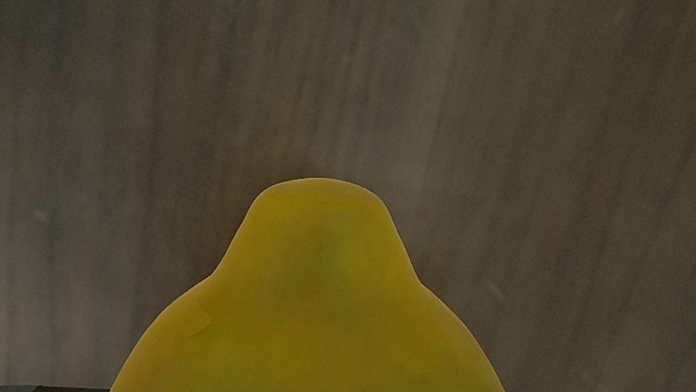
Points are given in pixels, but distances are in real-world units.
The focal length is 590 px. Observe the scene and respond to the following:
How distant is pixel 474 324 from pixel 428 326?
0.07m

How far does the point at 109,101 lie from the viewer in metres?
0.12

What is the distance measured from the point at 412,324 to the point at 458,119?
2.67 inches

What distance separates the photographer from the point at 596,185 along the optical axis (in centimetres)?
12.9

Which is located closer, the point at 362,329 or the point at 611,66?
the point at 362,329

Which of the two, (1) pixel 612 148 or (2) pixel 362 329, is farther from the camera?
(1) pixel 612 148

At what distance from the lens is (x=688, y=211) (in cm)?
13.1

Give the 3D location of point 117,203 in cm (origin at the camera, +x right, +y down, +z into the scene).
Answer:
(-5.0, 0.2, 12.5)

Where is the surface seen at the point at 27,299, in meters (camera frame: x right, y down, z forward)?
(-0.071, 0.023, 0.128)

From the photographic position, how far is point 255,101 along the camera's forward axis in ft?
0.40

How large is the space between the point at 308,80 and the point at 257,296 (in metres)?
0.07

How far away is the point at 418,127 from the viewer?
126mm

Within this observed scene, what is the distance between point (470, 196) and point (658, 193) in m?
0.04

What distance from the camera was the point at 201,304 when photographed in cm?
6.9

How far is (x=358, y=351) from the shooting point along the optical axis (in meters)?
0.06

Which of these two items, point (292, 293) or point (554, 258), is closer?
point (292, 293)

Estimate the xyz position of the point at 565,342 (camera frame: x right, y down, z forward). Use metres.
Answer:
(0.048, 0.032, 0.135)

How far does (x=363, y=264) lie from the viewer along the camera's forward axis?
0.219ft

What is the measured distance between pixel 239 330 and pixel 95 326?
0.08 meters

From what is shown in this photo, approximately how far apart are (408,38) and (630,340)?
8.2cm

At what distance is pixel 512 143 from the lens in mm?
127
